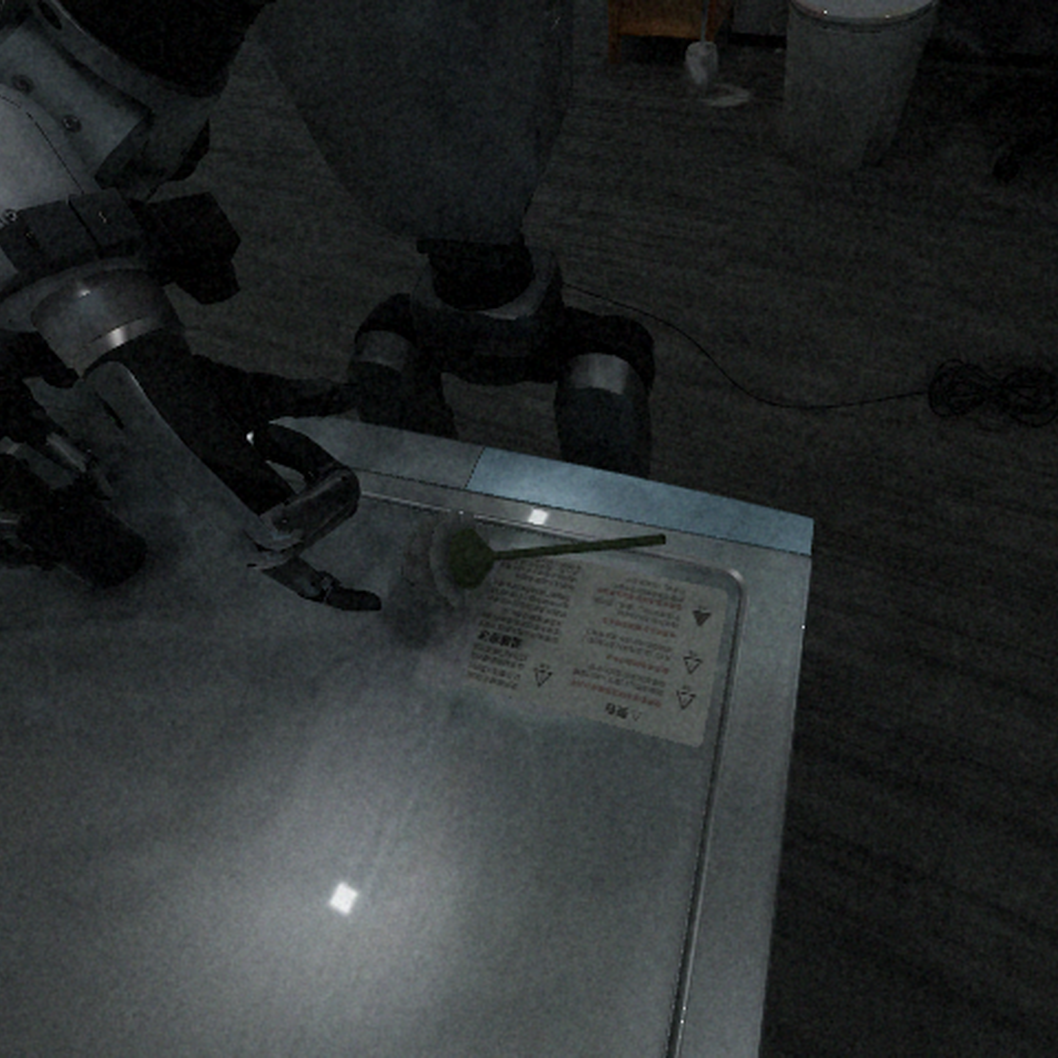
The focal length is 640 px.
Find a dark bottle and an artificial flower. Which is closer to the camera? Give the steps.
Dark bottle: pixel (95, 549), depth: about 37.7 cm
Artificial flower: pixel (455, 567), depth: about 33.7 cm
Depths: 33.7 < 37.7
Closer: artificial flower
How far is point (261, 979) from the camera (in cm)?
28.6
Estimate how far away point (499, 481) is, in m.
0.412
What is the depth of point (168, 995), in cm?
28.7
